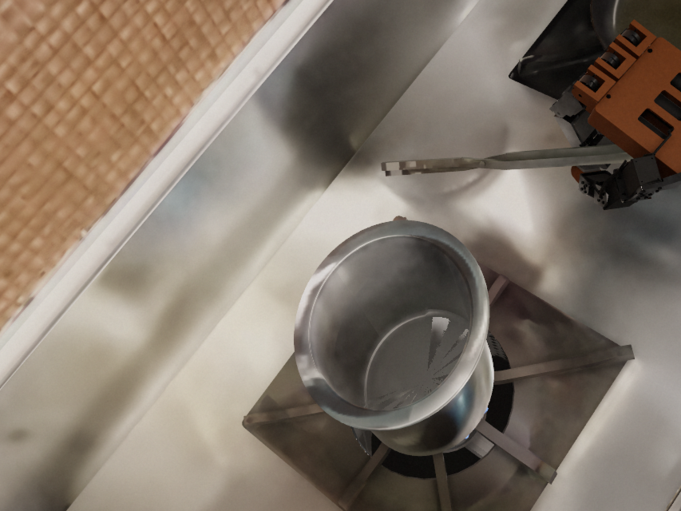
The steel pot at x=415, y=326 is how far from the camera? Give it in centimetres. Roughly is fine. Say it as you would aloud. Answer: one hundred five centimetres
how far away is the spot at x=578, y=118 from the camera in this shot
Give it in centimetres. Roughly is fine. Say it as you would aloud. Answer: ninety-seven centimetres
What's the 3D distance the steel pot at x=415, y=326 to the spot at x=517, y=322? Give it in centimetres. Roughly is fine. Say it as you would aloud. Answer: thirteen centimetres
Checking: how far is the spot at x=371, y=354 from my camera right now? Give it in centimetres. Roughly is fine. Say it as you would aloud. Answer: one hundred five centimetres
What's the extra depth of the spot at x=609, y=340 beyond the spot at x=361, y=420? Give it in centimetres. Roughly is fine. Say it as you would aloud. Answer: twenty centimetres
